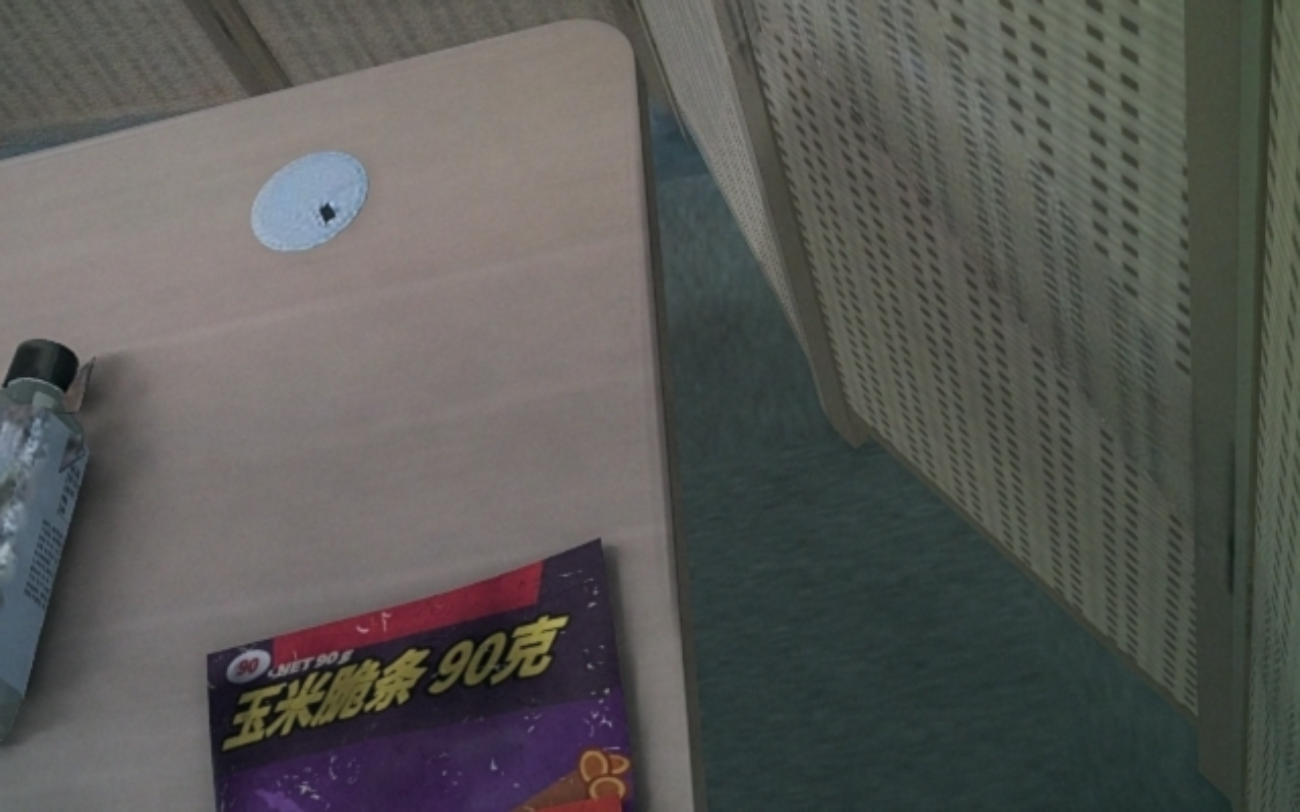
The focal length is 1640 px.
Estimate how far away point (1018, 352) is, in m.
1.112
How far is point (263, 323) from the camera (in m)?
0.920
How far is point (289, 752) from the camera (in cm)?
73.9
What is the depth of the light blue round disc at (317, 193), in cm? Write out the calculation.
True span ≈ 7.3 cm
Endpoints: (266, 245), (353, 158)
Apparent span = √((353 - 266)² + (245 - 158)²) = 123 px
Distance from the camera = focal length · true span / apparent span = 1640 · 7.3 / 123 = 97.3 cm
